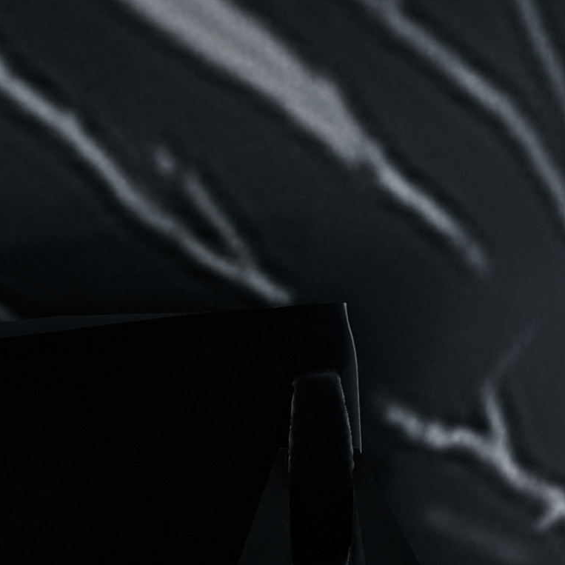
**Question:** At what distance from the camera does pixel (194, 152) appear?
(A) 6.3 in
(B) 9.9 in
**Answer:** (A) 6.3 in

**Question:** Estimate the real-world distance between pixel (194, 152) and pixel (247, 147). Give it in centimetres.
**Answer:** 1.3 cm

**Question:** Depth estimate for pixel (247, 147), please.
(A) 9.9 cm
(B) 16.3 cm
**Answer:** (B) 16.3 cm

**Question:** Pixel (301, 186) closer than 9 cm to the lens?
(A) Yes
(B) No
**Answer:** (B) No

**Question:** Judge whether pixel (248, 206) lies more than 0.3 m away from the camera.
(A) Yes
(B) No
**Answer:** (B) No

